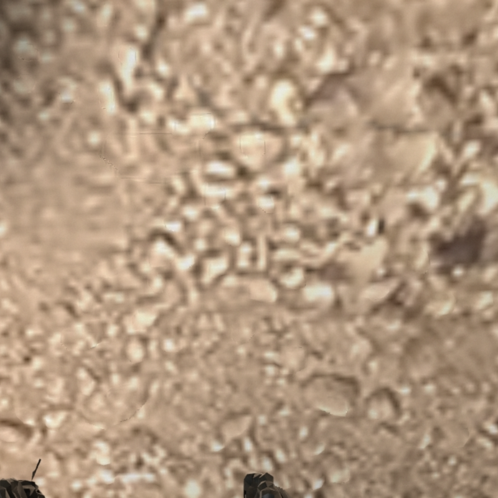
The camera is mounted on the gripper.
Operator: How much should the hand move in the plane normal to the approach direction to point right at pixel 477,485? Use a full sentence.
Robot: The sideways and vertical offset from the gripper's axis to pixel 477,485 is 6.4 centimetres right and 3.8 centimetres down.
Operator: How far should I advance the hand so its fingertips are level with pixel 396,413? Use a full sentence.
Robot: The forward offset of pixel 396,413 from the gripper's fingertips along the gripper's axis is 5.0 centimetres.
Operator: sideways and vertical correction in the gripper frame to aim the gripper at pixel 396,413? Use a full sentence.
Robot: To line the gripper up with pixel 396,413 in its own frame, it should move 4.7 centimetres right and 2.2 centimetres down.
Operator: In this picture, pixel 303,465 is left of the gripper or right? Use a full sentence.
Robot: Horizontally, pixel 303,465 is offset from the gripper to the right.
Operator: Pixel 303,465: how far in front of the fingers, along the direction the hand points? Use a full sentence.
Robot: The along-axis distance from the fingertips to pixel 303,465 works out to 4.7 centimetres.
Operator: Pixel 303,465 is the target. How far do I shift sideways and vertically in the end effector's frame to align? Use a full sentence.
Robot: Aligning the claw with pixel 303,465 in the gripper's own frame takes 2.9 centimetres right and 3.3 centimetres down.
